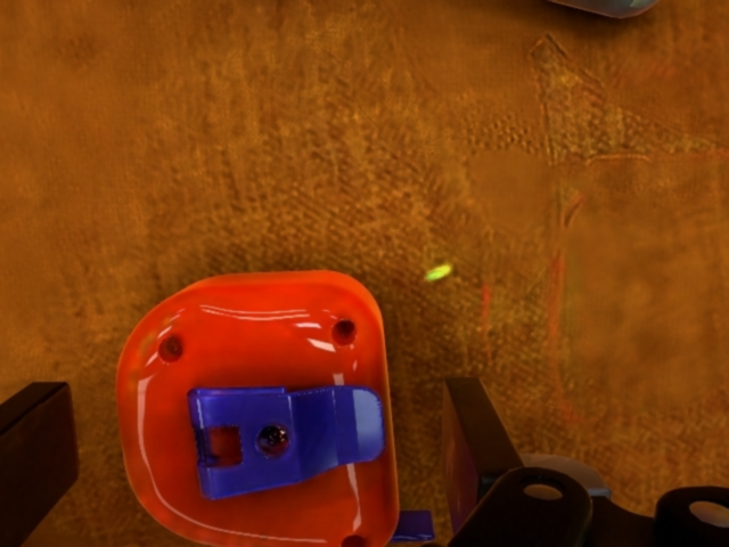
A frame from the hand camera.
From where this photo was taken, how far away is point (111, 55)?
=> 0.133 meters.
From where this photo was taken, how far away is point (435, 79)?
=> 0.132 meters.
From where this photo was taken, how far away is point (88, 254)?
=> 0.140 meters.
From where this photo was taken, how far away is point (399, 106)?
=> 0.133 meters.
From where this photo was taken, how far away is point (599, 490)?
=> 0.083 meters.
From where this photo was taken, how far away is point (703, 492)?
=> 0.072 meters.
